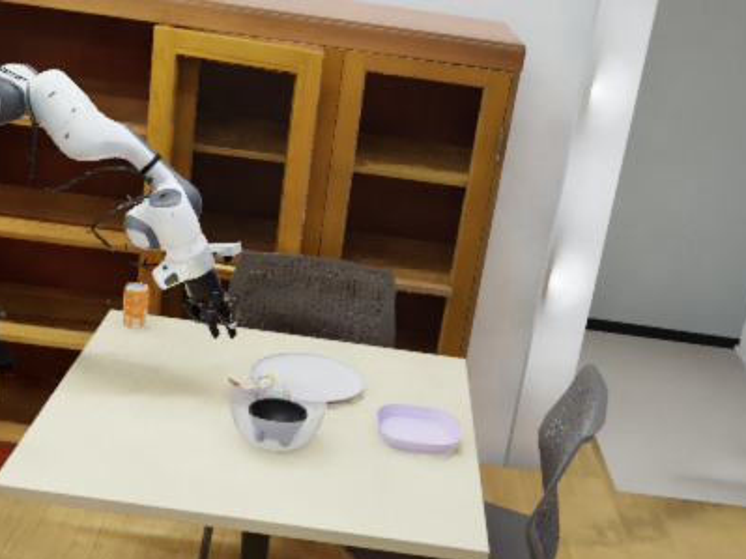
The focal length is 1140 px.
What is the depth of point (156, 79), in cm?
288.5
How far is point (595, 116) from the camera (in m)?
3.416
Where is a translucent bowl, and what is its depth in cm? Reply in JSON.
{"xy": [279, 436], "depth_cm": 225.3}
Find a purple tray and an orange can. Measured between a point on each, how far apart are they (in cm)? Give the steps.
Purple tray: at (414, 423), depth ≈ 250.9 cm
Orange can: at (133, 296), depth ≈ 274.3 cm
Difference in the image plane ≈ 72.4 cm
Depth difference = 274.3 − 250.9 = 23.4 cm
Straight-line distance = √(difference in the image plane² + depth difference²) = √(72.4² + 23.4²) = 76.1 cm
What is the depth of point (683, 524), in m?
3.703
